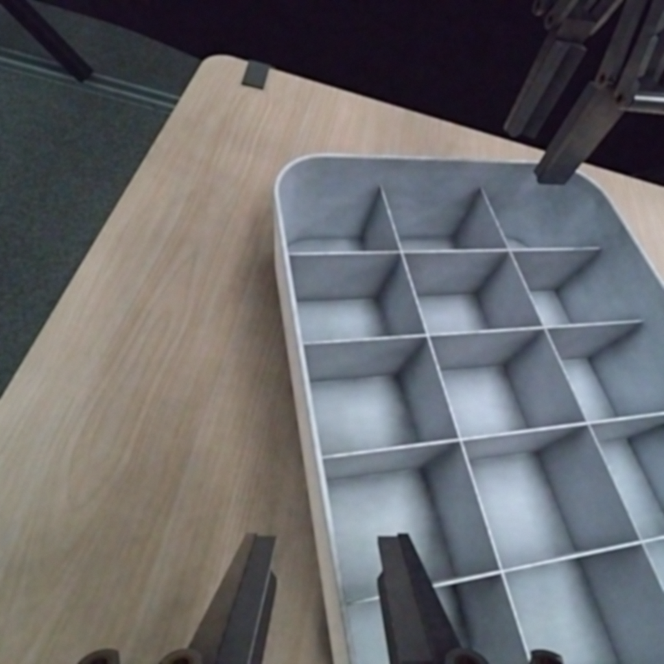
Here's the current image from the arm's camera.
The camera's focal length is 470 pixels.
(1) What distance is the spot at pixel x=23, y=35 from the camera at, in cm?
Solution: 132.1 centimeters
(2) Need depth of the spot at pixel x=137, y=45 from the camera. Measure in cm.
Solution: 140.1 centimeters
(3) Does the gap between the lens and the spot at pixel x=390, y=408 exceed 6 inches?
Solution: Yes
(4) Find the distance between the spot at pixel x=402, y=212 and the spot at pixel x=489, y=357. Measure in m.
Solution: 0.125 meters
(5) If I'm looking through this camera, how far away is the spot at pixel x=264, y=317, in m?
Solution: 0.322 meters
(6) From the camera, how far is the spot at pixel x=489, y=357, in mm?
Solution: 314 millimeters
